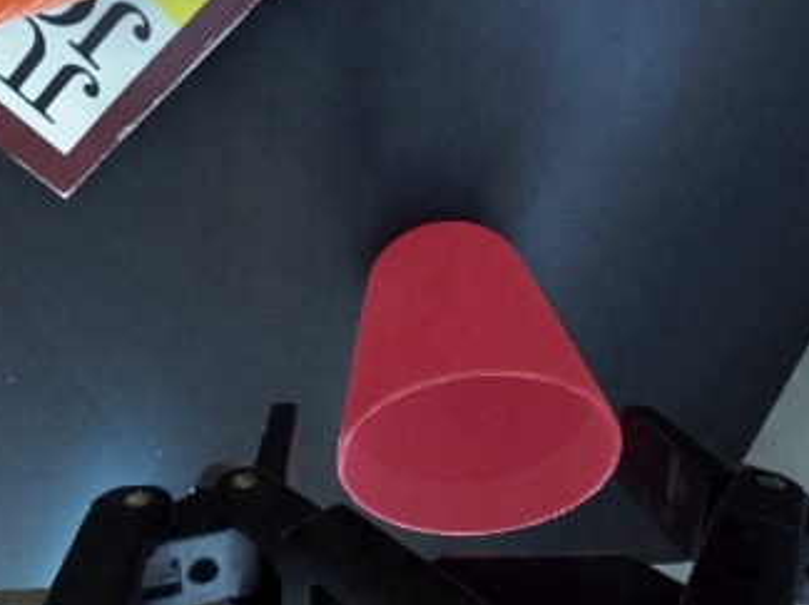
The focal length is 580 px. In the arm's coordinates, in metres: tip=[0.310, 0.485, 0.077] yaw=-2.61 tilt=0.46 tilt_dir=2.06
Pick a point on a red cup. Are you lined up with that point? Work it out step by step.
Red cup: pixel (519, 451)
Spot straight below the gripper: (428, 277)
Error right in the picture ≈ 0.028 m
Error up in the picture ≈ -0.027 m
Picture right, in the arm's axes = (cos(yaw), sin(yaw)) = (cos(-2.61), sin(-2.61)) = (-0.862, -0.507)
Picture up, in the arm's axes = (-sin(yaw), cos(yaw)) = (0.507, -0.862)
Move = error right × picture right + error up × picture up = 0.028 × (-0.862, -0.507) + (-0.027) × (0.507, -0.862) = (-0.038, 0.009) m
Target = tip + move = (0.310, 0.485) + (-0.038, 0.009) = (0.272, 0.494) m
Distance to move = √((-0.038)² + 0.009²) = 0.039 m
Lined up (within 0.02 m)? 0.039 ≥ 0.02, so no
